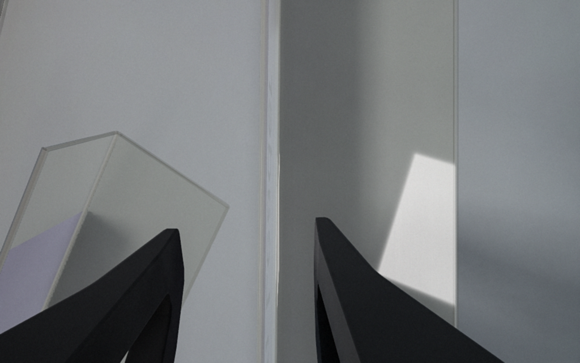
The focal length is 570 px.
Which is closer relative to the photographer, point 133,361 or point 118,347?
point 118,347

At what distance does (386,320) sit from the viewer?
0.073 meters

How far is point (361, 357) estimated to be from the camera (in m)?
0.064

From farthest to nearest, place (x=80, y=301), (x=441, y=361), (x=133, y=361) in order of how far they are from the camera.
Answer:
(x=133, y=361) > (x=80, y=301) > (x=441, y=361)

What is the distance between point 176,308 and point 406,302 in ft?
0.196

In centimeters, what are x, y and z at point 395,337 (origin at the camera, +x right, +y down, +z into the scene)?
(1.3, 1.9, 6.9)

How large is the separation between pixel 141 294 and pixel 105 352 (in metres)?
0.017

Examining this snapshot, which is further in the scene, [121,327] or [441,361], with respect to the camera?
[121,327]

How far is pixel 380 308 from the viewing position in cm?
7.6

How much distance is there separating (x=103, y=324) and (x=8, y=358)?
0.043 ft

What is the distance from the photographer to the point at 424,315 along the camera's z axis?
0.074 m

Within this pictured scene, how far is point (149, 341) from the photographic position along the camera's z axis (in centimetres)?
11.3

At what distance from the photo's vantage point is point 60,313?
0.081 meters

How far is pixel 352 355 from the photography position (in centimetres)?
6.9

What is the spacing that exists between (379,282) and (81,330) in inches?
1.66

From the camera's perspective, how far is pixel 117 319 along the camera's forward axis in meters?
0.085

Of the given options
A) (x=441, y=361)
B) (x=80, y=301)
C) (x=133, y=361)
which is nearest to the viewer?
(x=441, y=361)

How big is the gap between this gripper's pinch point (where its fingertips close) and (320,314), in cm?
2.4

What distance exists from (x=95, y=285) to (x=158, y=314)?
0.027 metres

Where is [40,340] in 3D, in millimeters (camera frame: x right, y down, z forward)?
(-32, 20, 74)

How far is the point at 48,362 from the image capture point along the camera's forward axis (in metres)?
0.068

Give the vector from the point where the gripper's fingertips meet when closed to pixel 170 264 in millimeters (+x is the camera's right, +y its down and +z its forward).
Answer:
(-15, 2, -12)

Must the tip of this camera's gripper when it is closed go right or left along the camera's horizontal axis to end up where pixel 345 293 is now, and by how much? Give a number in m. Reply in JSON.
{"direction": "right", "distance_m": 0.017}

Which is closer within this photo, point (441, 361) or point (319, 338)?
point (441, 361)

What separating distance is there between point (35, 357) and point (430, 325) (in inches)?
1.90

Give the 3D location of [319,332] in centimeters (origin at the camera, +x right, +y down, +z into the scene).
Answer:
(0.6, 2.9, 11.2)
